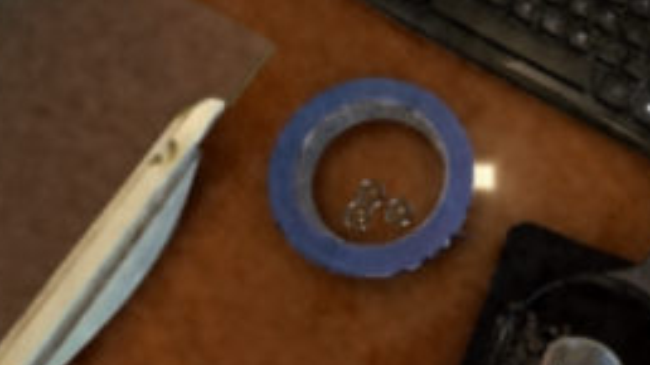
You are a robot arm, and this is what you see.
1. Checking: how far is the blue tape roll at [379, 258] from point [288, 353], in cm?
7.3 centimeters
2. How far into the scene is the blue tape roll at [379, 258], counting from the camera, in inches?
10.1 inches
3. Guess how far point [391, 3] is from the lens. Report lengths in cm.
30.2 centimeters
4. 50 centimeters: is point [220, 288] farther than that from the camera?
No
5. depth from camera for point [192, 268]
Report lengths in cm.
30.9 centimeters
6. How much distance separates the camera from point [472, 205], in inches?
10.8 inches
